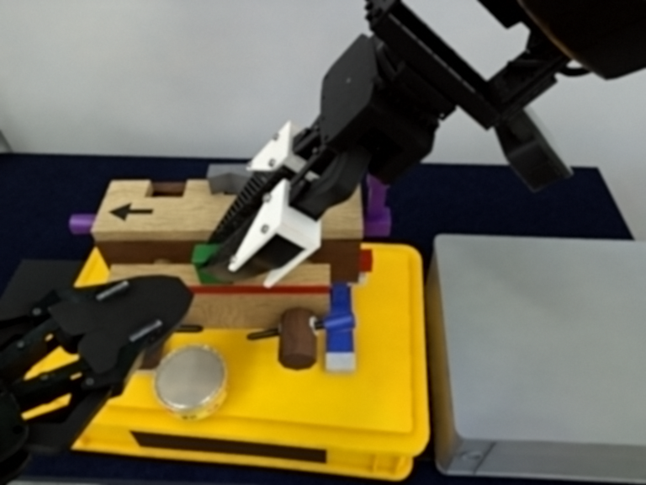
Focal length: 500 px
**Question:** How far is the blue-handled black rod located at 339,321 from where the picture was taken? Round it. Use a full sentence.
**Answer:** The camera is separated from the blue-handled black rod located at 339,321 by 45 cm.

**Question:** Tell me how far into the scene the spot at 210,466 sits, measured from the camera. Round it. Use a full sentence.
**Answer:** In this image, the depth of the spot at 210,466 is roughly 60 cm.

**Question:** need distance the round can located at 199,387 to the blue-handled black rod located at 339,321
Round it. Use a full sentence.
**Answer:** The 3D distance between the round can located at 199,387 and the blue-handled black rod located at 339,321 comes to 18 cm.

